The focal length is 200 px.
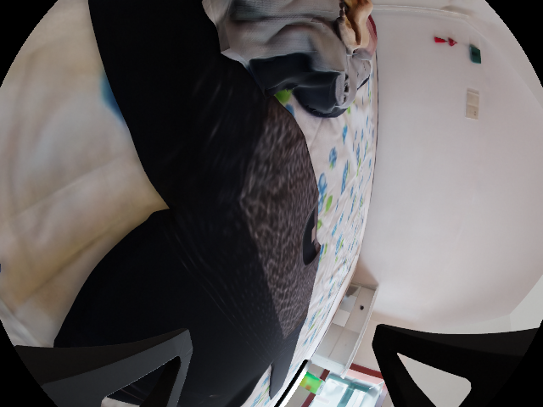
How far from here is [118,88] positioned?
0.280 feet

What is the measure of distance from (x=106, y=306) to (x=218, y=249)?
4.80 inches

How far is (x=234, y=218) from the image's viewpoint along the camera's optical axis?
210mm

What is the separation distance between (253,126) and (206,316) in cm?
21.6

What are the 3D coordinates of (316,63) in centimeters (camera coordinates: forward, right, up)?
(18.8, 5.0, 15.8)

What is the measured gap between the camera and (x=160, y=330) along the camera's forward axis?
147 millimetres

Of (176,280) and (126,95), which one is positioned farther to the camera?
(176,280)

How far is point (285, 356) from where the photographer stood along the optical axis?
52.2 centimetres

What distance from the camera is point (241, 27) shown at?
0.426 ft

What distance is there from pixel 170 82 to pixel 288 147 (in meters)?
0.182

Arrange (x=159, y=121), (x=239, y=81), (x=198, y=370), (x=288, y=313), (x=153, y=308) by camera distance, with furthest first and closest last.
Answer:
(x=288, y=313) → (x=198, y=370) → (x=239, y=81) → (x=153, y=308) → (x=159, y=121)

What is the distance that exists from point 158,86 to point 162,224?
101 mm

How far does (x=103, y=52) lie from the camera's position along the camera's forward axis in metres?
0.067

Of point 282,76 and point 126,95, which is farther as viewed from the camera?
point 282,76

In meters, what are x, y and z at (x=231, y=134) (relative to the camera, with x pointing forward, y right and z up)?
(0.180, -0.038, 0.065)

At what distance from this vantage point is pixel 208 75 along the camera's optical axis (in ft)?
0.450

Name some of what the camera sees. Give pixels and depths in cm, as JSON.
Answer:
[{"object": "grey garment", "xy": [299, 47], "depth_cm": 16.8}, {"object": "black phone", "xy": [305, 365], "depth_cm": 28.3}]

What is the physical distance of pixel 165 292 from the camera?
15.0cm
